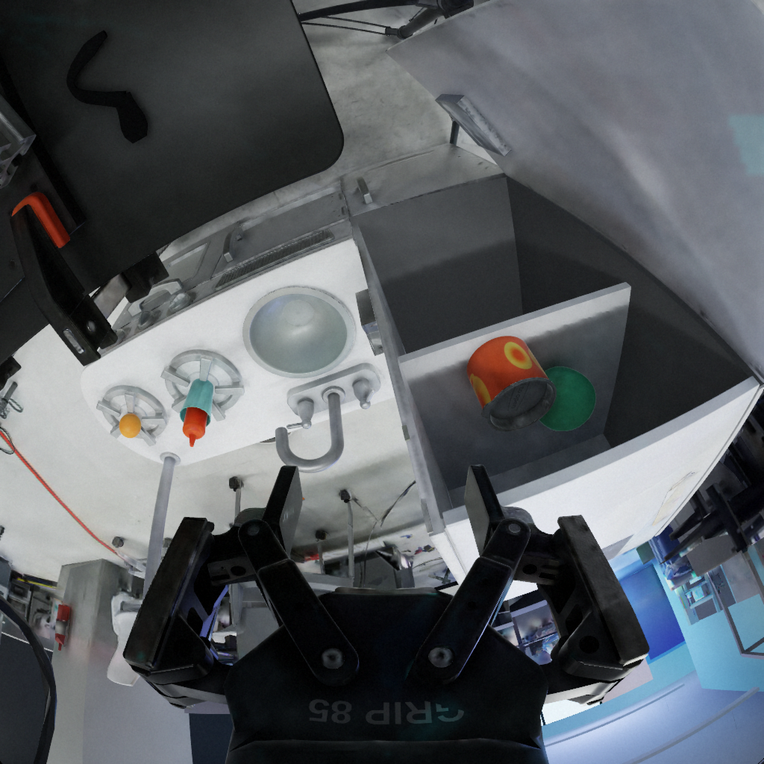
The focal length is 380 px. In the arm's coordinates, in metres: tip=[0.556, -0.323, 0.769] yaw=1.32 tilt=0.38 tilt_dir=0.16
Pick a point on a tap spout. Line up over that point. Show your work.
Tap spout: at (290, 458)
Where the gripper would land: (325, 158)
Error right in the picture ≈ -0.092 m
Error up in the picture ≈ -0.275 m
Picture right, in the arm's axes = (cos(yaw), sin(yaw)) = (cos(1.32), sin(1.32)) = (0.248, 0.969)
Picture up, in the arm's axes = (-sin(yaw), cos(yaw)) = (-0.969, 0.248)
Move = error right × picture right + error up × picture up = -0.092 × (0.248, 0.969) + (-0.275) × (-0.969, 0.248) = (0.244, -0.157) m
New position = tip + move = (0.556, -0.323) + (0.244, -0.157) = (0.800, -0.480) m
Distance to move = √(0.244² + (-0.157)²) = 0.290 m
Lined up to begin with (within 0.02 m)? 0.290 ≥ 0.02, so no
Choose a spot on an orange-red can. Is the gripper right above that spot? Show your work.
Orange-red can: at (517, 364)
Where the gripper would land: (325, 158)
Error right in the picture ≈ 0.130 m
Error up in the picture ≈ -0.043 m
Picture right, in the arm's axes = (cos(yaw), sin(yaw)) = (cos(1.32), sin(1.32)) = (0.248, 0.969)
Picture up, in the arm's axes = (-sin(yaw), cos(yaw)) = (-0.969, 0.248)
Move = error right × picture right + error up × picture up = 0.130 × (0.248, 0.969) + (-0.043) × (-0.969, 0.248) = (0.074, 0.115) m
New position = tip + move = (0.556, -0.323) + (0.074, 0.115) = (0.630, -0.208) m
Distance to move = √(0.074² + 0.115²) = 0.137 m
Lined up (within 0.02 m)? 0.137 ≥ 0.02, so no
